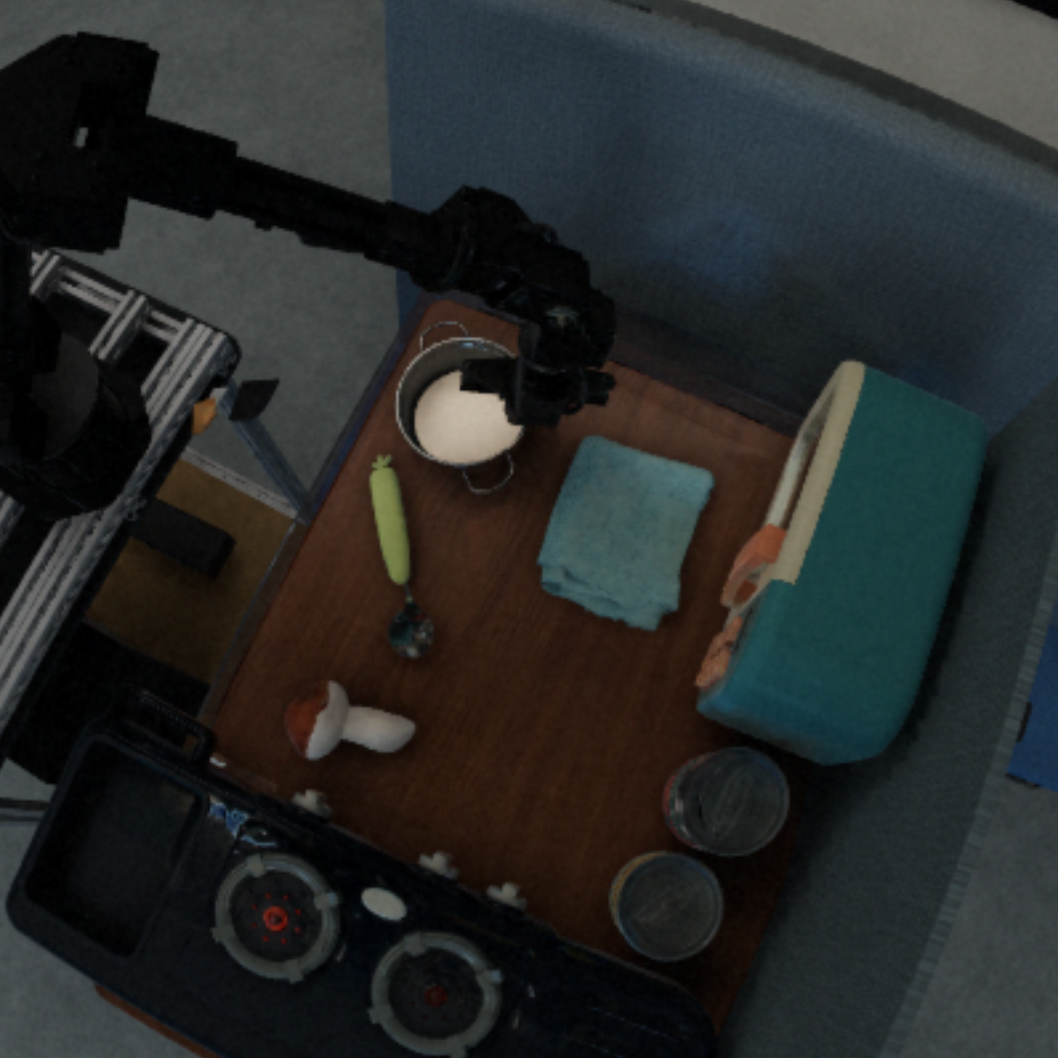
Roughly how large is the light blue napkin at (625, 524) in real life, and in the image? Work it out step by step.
Actual size: about 12.1 cm
Edges: (597, 613), (648, 452)
Size in pixels = sqrt((648 - 597)^2 + (613 - 452)^2) = 169 px
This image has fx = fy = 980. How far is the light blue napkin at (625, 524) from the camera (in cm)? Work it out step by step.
Depth = focal length * actual size / size in pixels = 980 * 12.1 / 169 = 70.2 cm
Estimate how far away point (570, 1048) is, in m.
0.534
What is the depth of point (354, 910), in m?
0.562
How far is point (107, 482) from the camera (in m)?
0.684
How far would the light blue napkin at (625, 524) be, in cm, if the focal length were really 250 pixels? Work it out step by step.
Depth = focal length * actual size / size in pixels = 250 * 12.1 / 169 = 17.9 cm
